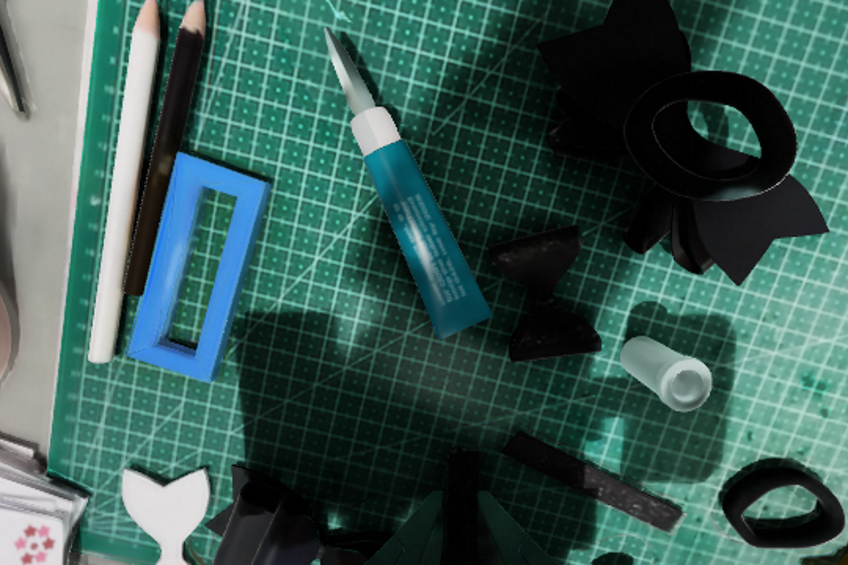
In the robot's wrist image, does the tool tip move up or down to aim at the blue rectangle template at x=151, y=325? up
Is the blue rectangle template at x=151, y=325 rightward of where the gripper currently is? no
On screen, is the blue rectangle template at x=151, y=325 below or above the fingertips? above
